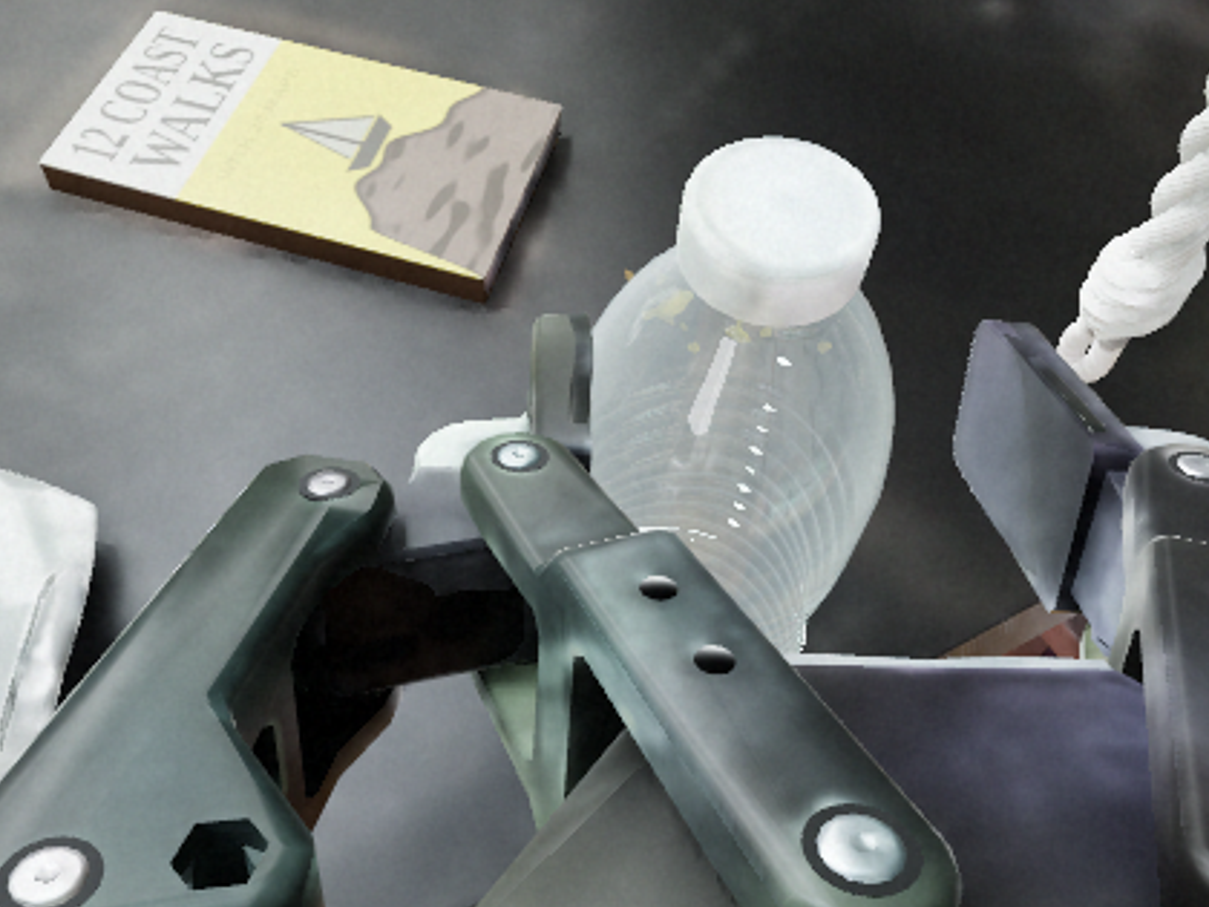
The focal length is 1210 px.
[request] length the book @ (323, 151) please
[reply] 17.6 cm.
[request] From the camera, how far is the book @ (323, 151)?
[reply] 44.8 cm.
